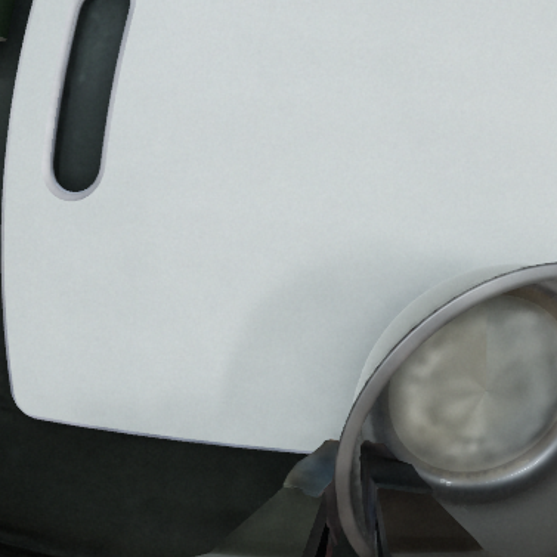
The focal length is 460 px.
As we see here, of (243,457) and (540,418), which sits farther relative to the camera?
(243,457)

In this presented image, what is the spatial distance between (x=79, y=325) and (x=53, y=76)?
0.315ft

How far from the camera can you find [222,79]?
0.151 meters

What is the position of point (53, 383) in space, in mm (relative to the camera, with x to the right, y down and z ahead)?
(-98, 41, 180)

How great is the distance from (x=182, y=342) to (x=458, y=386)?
0.347ft

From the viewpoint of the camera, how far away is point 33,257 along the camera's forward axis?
167 mm

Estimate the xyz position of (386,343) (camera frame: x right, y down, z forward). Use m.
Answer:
(0.029, 0.018, 0.122)

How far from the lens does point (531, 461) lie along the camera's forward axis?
16.0cm

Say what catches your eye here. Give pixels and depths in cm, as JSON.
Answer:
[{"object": "white cutting board", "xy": [254, 194], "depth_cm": 16.1}]

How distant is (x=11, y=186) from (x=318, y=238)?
122 mm

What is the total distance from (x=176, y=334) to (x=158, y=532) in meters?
0.115

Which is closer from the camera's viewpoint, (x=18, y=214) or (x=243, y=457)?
(x=18, y=214)

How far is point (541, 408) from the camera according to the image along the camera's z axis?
0.156m

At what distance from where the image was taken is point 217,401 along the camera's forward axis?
0.181 meters

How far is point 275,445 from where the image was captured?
18.6 cm

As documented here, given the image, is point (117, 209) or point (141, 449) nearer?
point (117, 209)

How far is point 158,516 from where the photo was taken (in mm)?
206

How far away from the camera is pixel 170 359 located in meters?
0.177
